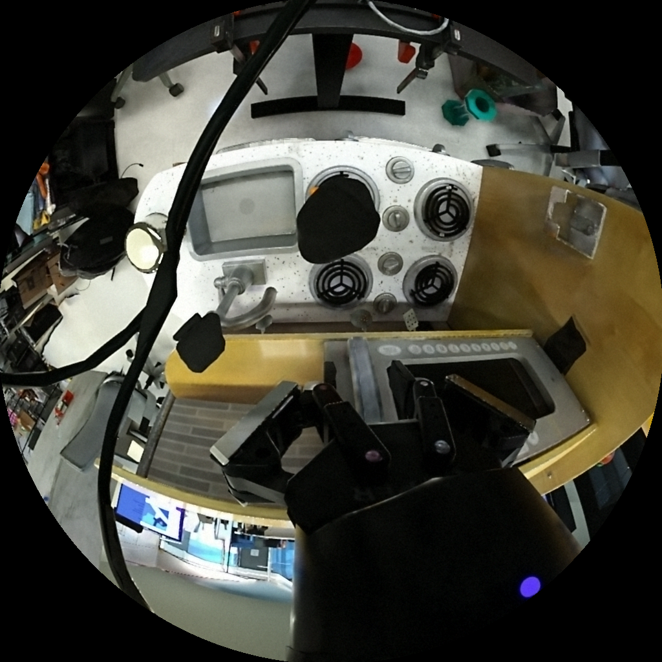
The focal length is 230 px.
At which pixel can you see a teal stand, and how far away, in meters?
[452,112], 0.542 meters

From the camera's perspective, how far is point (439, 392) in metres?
0.122

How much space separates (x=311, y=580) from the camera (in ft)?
0.086

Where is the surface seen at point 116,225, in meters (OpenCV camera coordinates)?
(-0.978, -0.478, 0.638)

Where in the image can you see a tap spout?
(250, 315)

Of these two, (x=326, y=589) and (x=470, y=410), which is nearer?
(x=326, y=589)

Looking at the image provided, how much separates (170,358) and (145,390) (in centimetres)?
118.7

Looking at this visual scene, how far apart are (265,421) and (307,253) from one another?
7.1 cm

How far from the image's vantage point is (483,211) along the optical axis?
0.340 metres

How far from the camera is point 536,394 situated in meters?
0.183

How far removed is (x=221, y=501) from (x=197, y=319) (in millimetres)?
134

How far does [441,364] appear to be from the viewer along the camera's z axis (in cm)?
22.7

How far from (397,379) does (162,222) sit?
1.609 ft

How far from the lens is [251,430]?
80 mm

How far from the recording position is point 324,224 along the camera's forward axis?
0.134 ft

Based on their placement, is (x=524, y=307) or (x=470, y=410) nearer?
(x=470, y=410)

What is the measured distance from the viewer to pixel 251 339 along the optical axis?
0.800ft

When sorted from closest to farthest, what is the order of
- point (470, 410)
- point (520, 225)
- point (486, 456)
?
point (486, 456), point (470, 410), point (520, 225)

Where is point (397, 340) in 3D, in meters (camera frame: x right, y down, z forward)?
(0.074, 0.011, 0.251)
